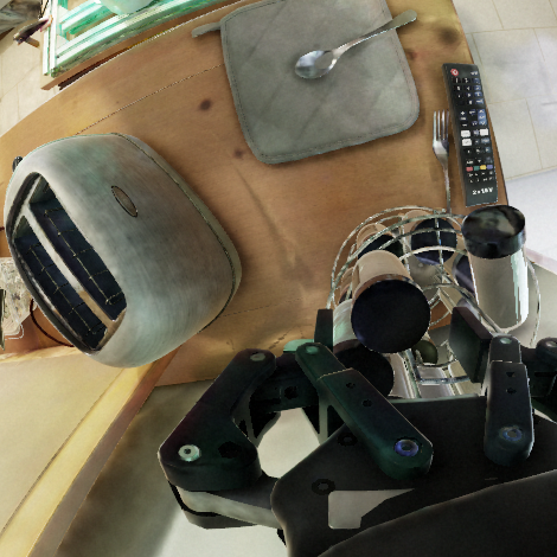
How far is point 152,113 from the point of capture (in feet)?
1.31

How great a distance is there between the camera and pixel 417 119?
349 mm

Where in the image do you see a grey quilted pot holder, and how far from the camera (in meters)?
(279, 126), 0.370 meters

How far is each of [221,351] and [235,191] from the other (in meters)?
0.22

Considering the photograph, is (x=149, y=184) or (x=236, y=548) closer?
(x=236, y=548)

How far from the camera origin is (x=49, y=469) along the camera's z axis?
23.6 centimetres

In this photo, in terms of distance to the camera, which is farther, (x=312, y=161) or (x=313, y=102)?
(x=312, y=161)

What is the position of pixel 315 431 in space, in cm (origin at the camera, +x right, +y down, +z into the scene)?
(1.1, 5.3, 11.1)

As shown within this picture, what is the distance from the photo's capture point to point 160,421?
18.21 inches

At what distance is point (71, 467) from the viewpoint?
236mm

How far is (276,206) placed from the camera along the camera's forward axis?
41.0cm

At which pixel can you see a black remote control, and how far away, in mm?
[462, 110], 313 mm

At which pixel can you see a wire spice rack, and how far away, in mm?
(420, 276), 398 mm

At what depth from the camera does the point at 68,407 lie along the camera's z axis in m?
0.33

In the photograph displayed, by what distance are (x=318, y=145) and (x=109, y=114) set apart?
300 millimetres

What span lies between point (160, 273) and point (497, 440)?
277 millimetres

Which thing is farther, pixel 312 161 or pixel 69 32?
pixel 69 32

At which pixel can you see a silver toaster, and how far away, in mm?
(157, 281), 285 mm

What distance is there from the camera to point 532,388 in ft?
0.33

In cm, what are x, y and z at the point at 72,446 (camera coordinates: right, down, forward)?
(-20.0, 16.1, 26.5)
